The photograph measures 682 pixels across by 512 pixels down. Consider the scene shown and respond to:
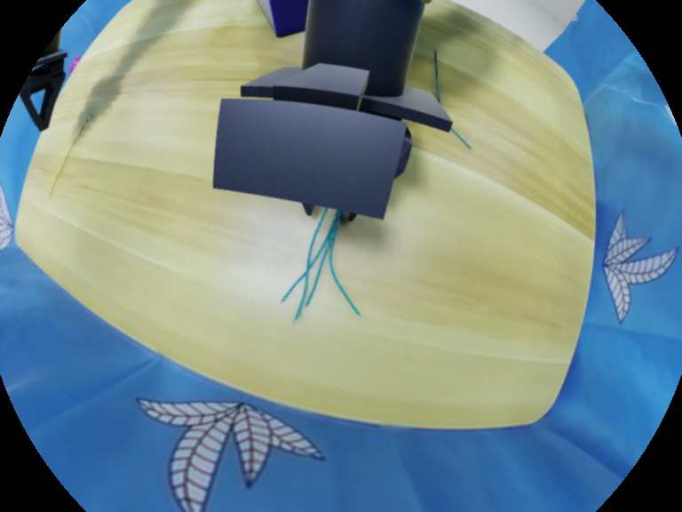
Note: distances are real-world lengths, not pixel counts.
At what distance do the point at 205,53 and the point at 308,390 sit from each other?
0.391m

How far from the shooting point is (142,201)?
194 mm

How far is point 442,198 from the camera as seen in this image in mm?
208

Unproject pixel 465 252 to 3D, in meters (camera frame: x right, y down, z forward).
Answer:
(0.114, -0.003, 0.208)

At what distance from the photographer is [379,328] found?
0.663 feet

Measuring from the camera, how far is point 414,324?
204 millimetres

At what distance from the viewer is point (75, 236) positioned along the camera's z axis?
18.7cm

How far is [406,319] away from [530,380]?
7.62 inches

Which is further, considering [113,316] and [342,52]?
[113,316]

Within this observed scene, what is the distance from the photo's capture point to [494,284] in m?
0.208

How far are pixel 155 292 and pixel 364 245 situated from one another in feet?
0.669

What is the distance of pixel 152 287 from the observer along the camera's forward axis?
19.3cm

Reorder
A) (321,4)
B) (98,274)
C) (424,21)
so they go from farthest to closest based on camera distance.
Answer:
(424,21), (98,274), (321,4)

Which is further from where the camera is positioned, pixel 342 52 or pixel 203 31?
pixel 203 31

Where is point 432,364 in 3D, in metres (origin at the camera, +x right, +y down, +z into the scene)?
(0.085, 0.100, 0.204)

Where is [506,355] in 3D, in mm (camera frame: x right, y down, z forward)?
(175, 105, 208)

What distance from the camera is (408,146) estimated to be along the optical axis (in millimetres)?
110

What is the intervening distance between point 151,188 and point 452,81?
0.344m

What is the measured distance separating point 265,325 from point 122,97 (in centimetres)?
35.9

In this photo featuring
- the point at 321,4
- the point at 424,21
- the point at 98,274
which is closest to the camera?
the point at 321,4

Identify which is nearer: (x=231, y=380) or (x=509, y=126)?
(x=231, y=380)

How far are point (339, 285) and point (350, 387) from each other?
9.3cm

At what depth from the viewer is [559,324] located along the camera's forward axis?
0.213 meters
